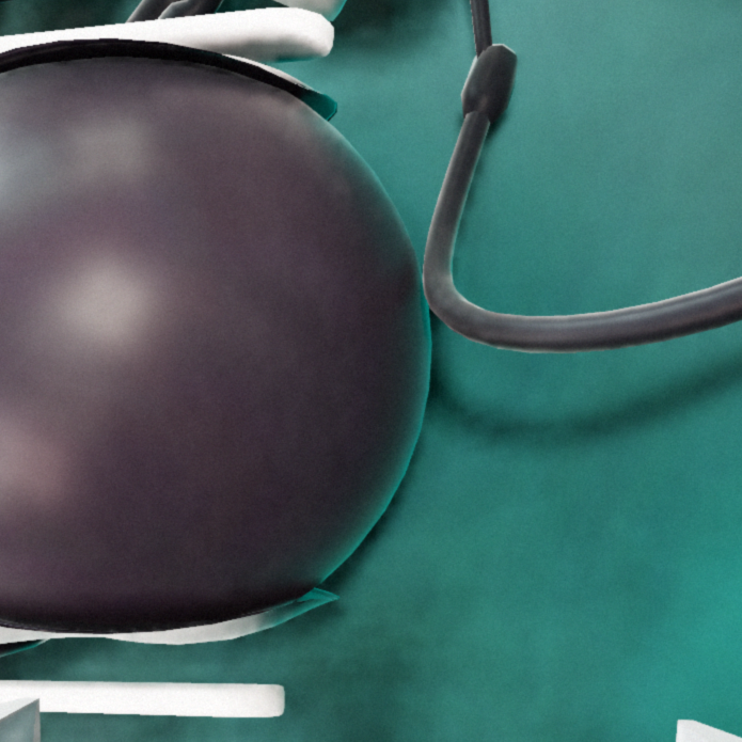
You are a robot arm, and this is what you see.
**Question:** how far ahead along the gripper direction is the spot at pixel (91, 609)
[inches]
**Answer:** Looking down the gripper's axis, the fingertips are behind the spot at pixel (91, 609) by 2.2 inches.

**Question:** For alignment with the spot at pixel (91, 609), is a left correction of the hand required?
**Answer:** yep

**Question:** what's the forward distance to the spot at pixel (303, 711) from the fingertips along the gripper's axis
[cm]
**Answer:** Along the tool axis, the spot at pixel (303, 711) sits beyond the tool tip by 10.4 centimeters.

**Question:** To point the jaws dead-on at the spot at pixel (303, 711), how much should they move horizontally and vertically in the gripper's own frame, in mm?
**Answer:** Aligning the claw with the spot at pixel (303, 711) in the gripper frame takes 12 millimeters to the left and 49 millimeters down.

